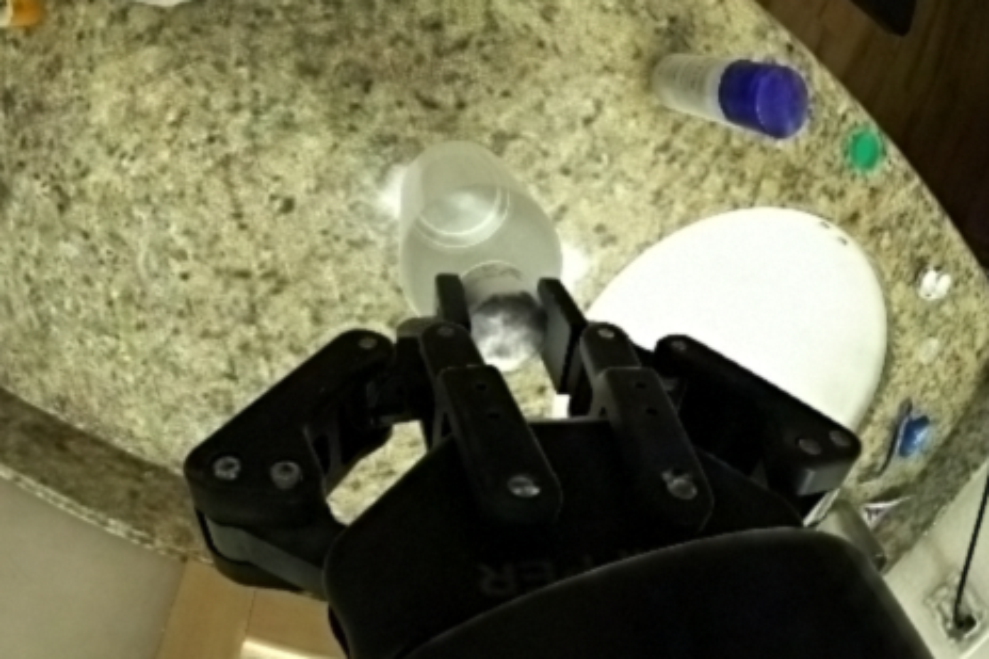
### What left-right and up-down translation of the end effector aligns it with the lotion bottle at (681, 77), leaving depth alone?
right by 5.1 in, up by 3.0 in

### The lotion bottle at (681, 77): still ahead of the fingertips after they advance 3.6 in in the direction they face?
yes

